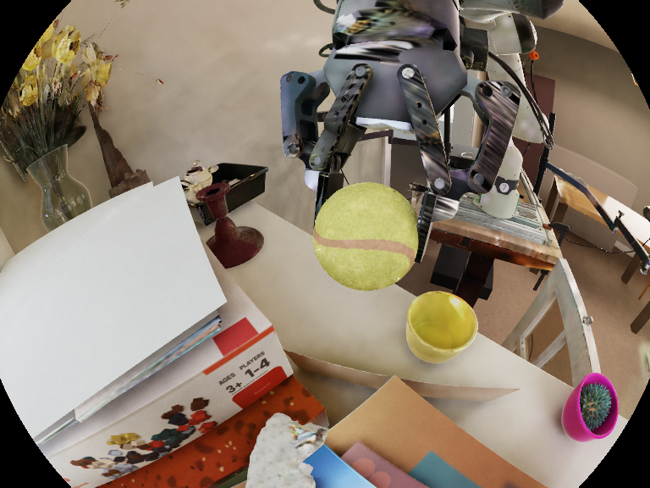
Depth to the yellow green tennis ball at (367, 213), please. Tell me briefly. I'd say 4 in.
How far is the dark candlestick holder at (226, 244) from me, looking through this camera? Tell me briefly. That's 12 in.
The papers at (82, 345) closer than 1 in to the lens? no
Pick the nearer of the bookmark at (301, 363) and the spot at (224, 477). Tell me briefly. That would be the spot at (224, 477).
How do the yellow container at (444, 317) and the spot at (524, 188) compare, which is closer to the camera? Tell me briefly. The nearer one is the yellow container at (444, 317).
From this vantage point, how far off is the spot at (165, 64)? Tell me briefly. Looks like 16 in.
How far away from the viewer does the spot at (422, 111) sit? Tell me briefly. I'd estimate 4 in.
From the camera's point of view, is the spot at (475, 391) or the spot at (290, 442) farther away? Tell me briefly. The spot at (475, 391) is more distant.
